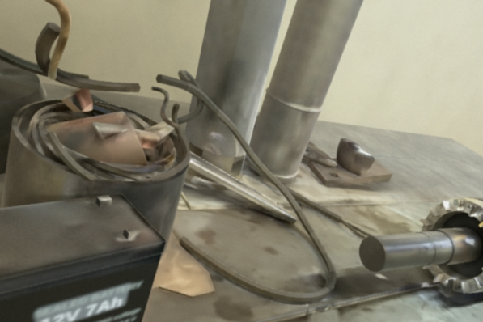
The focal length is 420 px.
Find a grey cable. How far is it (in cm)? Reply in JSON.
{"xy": [191, 86], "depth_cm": 42.6}
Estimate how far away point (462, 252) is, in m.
0.505
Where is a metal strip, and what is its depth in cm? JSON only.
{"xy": [263, 202], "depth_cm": 54.9}
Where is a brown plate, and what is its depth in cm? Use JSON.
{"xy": [332, 175], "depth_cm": 75.6}
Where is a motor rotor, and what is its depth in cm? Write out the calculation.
Location: (480, 253)
Edge pixels: (465, 197), (465, 292)
Size in pixels = 292 − 197 = 95 px
Actual size ≈ 11.7 cm
Distance = focal length × actual size ÷ size in pixels = 420 × 11.7 ÷ 95 = 51.7 cm
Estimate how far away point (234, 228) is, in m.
0.512
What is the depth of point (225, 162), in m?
0.569
